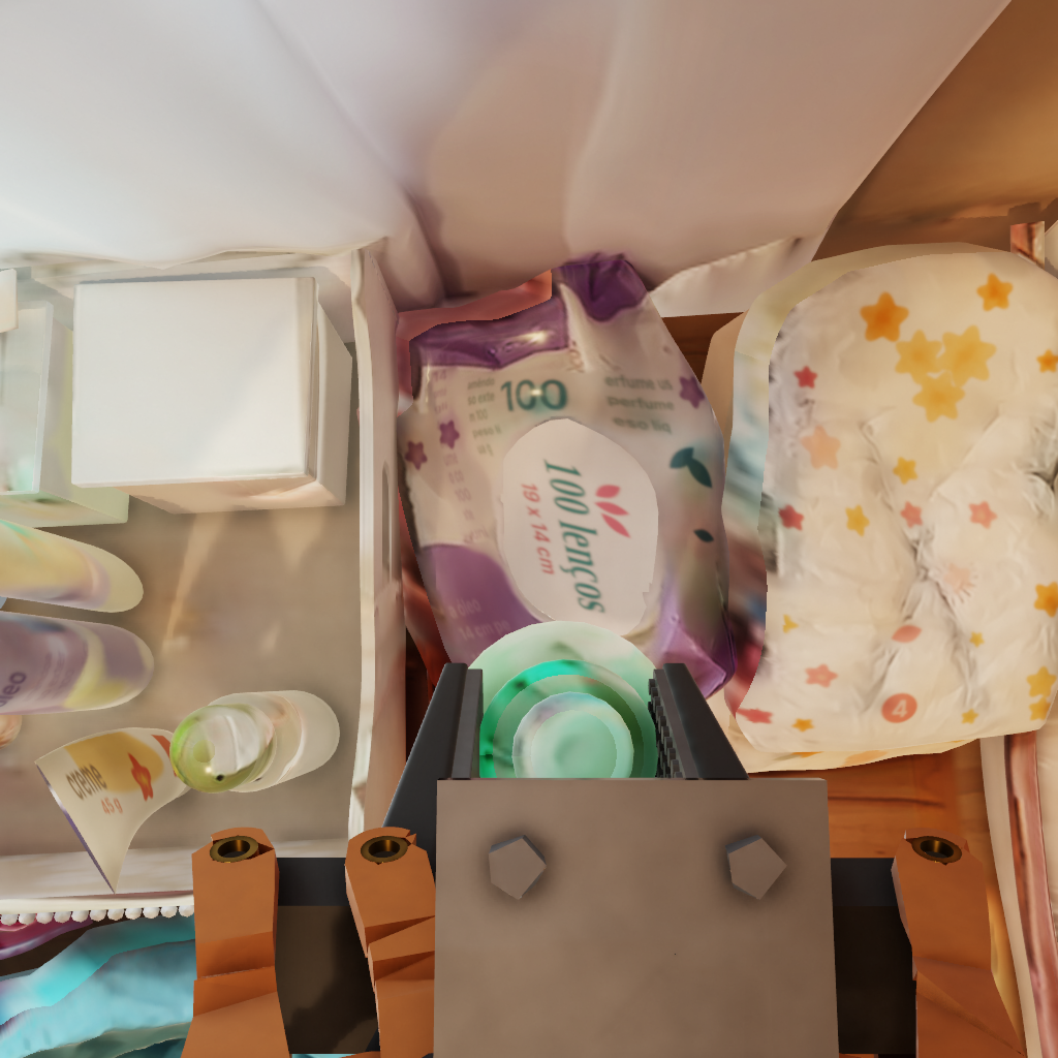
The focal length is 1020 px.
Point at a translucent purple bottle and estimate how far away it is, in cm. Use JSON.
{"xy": [56, 665], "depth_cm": 36.6}
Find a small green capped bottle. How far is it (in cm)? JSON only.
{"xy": [294, 721], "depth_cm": 38.0}
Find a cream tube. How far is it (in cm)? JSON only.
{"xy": [138, 763], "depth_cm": 40.2}
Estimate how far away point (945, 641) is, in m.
0.405
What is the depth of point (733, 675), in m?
0.430
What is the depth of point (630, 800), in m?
0.070
